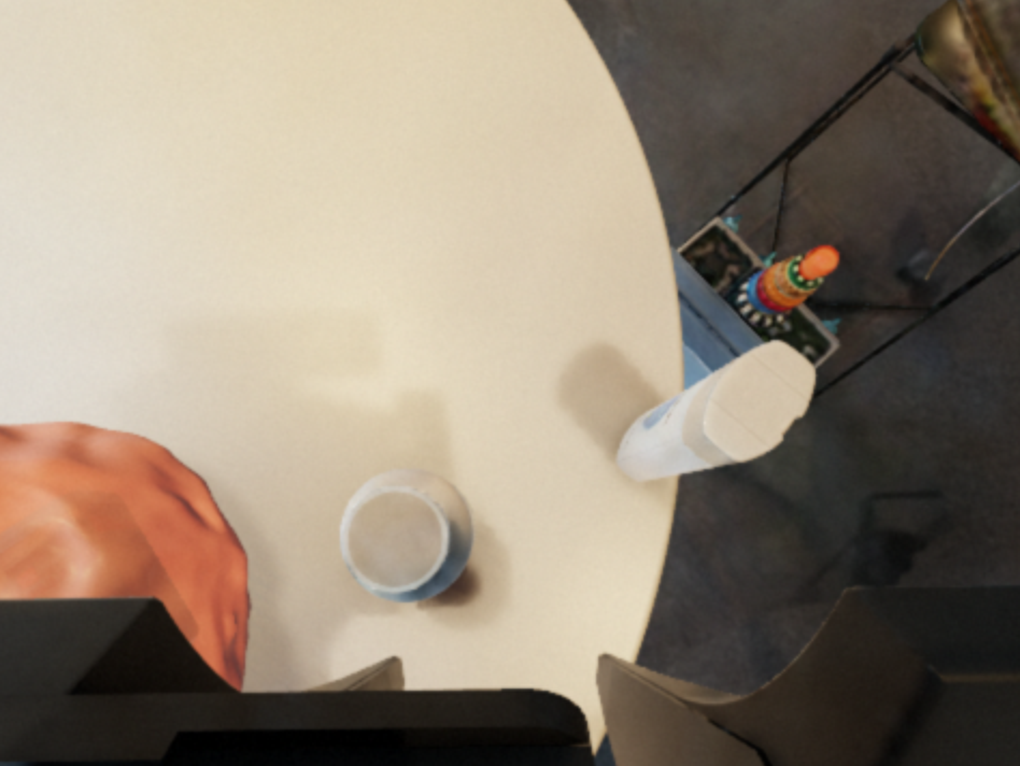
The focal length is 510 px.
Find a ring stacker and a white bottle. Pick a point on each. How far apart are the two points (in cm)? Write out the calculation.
Ring stacker: pixel (767, 289), depth ≈ 94.3 cm
White bottle: pixel (650, 442), depth ≈ 22.9 cm
Difference in the image plane ≈ 52.0 cm
Depth difference = 94.3 - 22.9 = 71.4 cm
Distance = √(difference in the image plane² + depth difference²) = √(52.0² + 71.4²) = 88.3 cm
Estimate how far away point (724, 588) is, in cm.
133.2
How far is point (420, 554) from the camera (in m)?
0.187
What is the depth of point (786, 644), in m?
1.321
